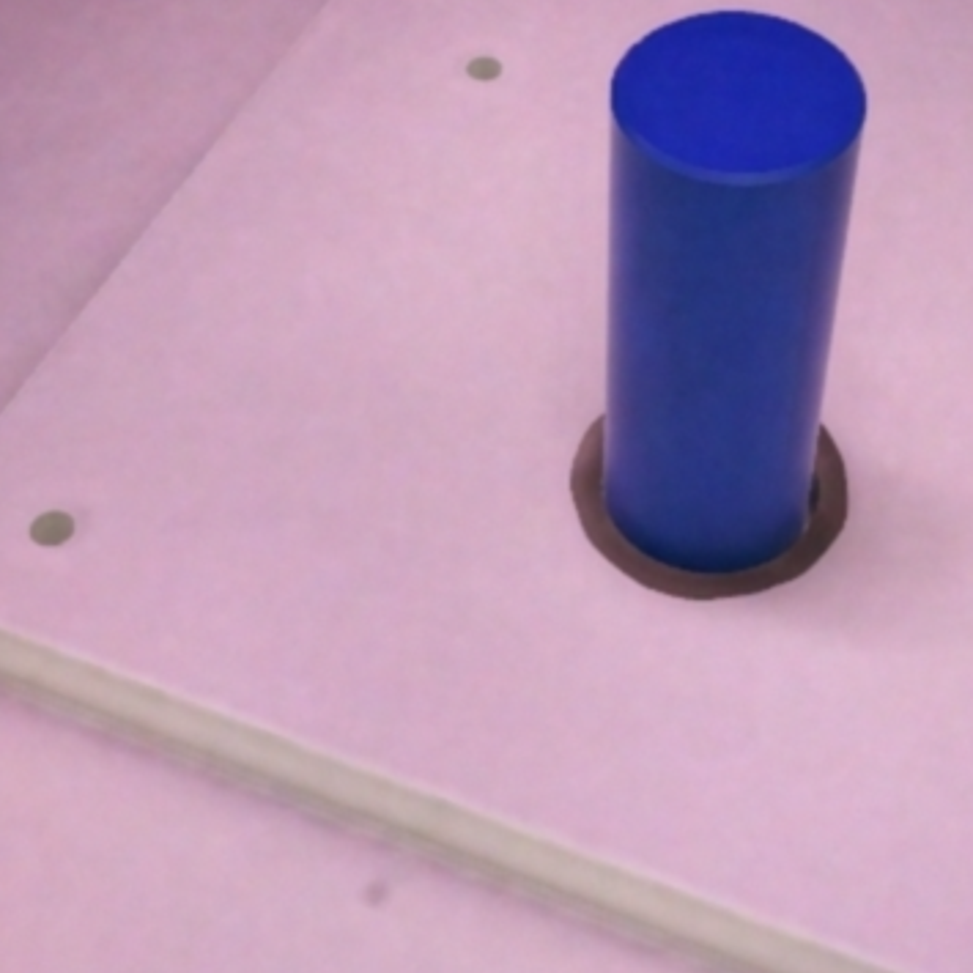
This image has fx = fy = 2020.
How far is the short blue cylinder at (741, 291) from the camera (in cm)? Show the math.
True size ≈ 1.6 cm
Edges: (606, 290), (838, 293)
Apparent size = √((838 − 606)² + (293 − 290)²) = 232 px
Depth = focal length × true size ÷ apparent size = 2020 × 1.6 ÷ 232 = 13.9 cm
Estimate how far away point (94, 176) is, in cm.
19.1
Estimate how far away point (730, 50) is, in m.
0.13
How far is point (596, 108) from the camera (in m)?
0.19
